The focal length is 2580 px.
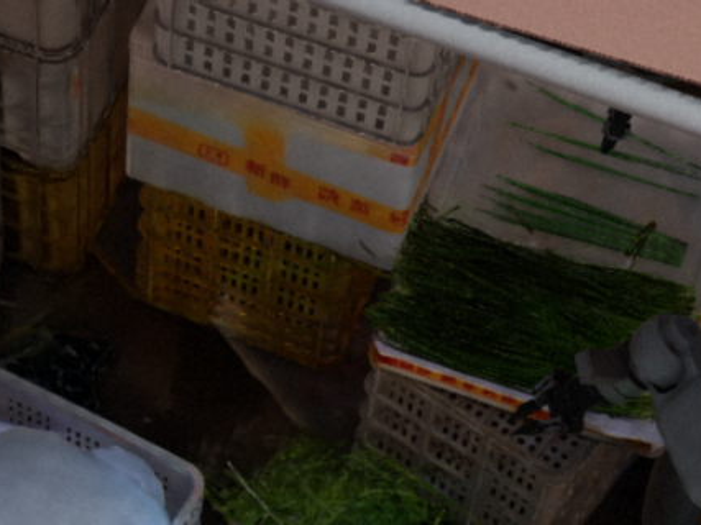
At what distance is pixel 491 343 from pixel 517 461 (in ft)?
0.579

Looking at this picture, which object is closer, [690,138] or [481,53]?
[481,53]

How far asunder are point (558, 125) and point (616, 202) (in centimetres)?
16.3

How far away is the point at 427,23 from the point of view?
6.815ft

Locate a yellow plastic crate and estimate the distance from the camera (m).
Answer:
(335, 333), 4.116 m

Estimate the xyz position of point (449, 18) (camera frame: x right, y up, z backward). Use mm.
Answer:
(79, 197, -2078)

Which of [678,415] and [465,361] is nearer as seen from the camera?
[678,415]

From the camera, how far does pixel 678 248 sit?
3898 mm

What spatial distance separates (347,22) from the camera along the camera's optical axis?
338.3 centimetres

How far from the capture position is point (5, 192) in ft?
13.371

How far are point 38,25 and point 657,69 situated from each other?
70.88 inches

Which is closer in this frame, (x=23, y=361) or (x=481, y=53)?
(x=481, y=53)

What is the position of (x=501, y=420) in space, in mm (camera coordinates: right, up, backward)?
(220, -231, -3751)

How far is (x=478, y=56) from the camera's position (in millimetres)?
2078

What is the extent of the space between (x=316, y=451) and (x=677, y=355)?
33.11 inches

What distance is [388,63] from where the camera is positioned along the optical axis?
3.423 m

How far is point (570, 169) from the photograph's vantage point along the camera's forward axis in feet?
13.002

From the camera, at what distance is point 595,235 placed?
389.6 cm
